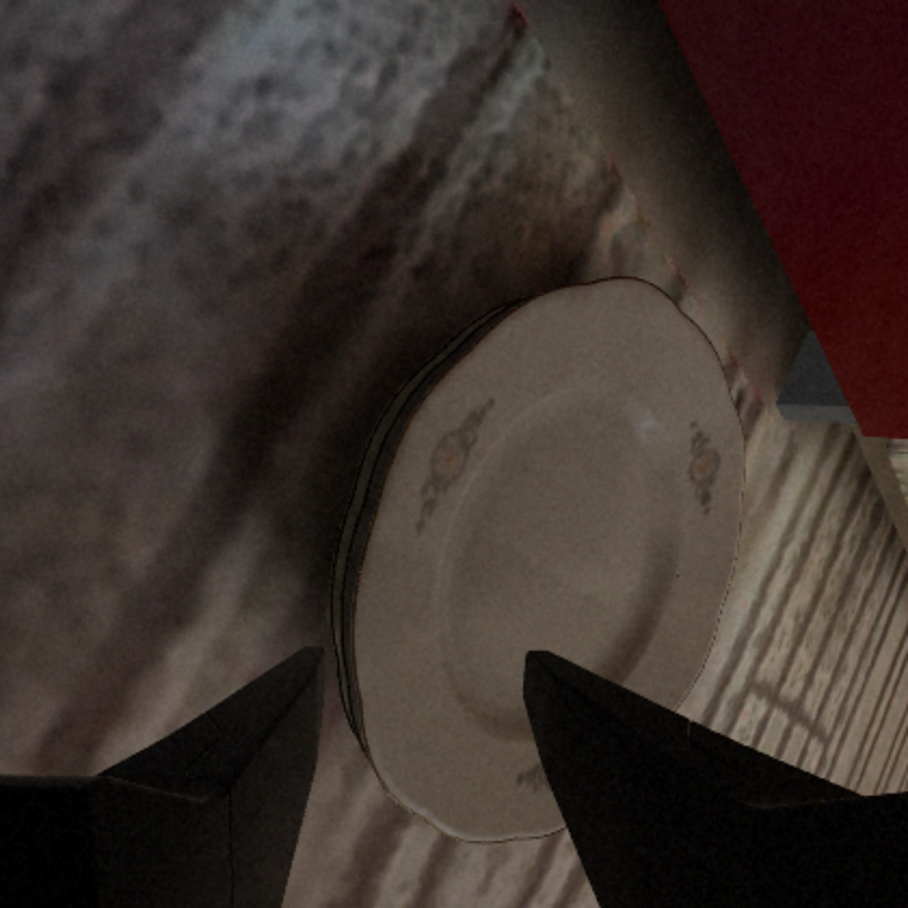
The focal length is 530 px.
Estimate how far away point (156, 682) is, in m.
0.143
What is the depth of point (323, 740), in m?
0.175
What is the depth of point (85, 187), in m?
0.116
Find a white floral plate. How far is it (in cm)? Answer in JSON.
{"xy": [513, 463], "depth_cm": 16.2}
